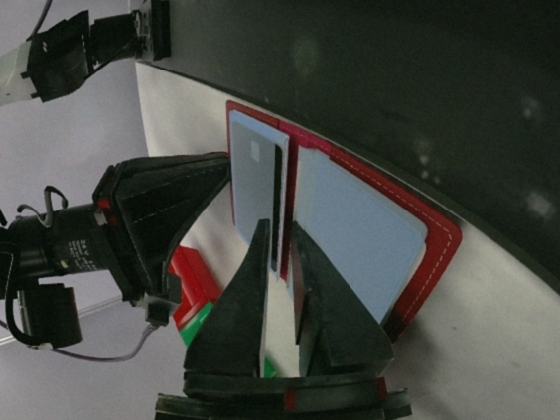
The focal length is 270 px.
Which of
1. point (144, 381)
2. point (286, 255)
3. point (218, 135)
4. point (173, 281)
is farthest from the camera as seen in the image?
point (144, 381)

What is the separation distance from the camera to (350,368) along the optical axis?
0.073 m

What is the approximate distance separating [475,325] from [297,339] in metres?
0.083

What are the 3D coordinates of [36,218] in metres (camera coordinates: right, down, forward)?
(-0.199, 0.007, 0.158)

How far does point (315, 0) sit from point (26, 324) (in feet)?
0.907

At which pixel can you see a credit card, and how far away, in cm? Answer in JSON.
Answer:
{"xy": [277, 173], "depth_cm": 13.3}

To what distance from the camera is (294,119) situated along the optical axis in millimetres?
126

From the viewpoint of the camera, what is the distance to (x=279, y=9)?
0.317 ft

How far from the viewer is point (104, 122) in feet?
1.802

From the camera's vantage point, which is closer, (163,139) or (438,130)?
(438,130)

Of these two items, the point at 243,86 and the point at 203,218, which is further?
the point at 203,218

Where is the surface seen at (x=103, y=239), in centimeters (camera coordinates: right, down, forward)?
(-11.5, 1.9, 15.0)

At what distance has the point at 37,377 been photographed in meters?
0.504

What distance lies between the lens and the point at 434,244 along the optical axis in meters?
0.071

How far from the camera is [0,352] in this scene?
50.7 centimetres

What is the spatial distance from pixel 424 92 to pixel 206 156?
0.154 metres

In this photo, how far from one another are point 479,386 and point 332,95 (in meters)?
0.128

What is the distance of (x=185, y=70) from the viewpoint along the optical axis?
0.214 metres

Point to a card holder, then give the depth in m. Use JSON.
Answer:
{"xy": [336, 187], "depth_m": 0.095}
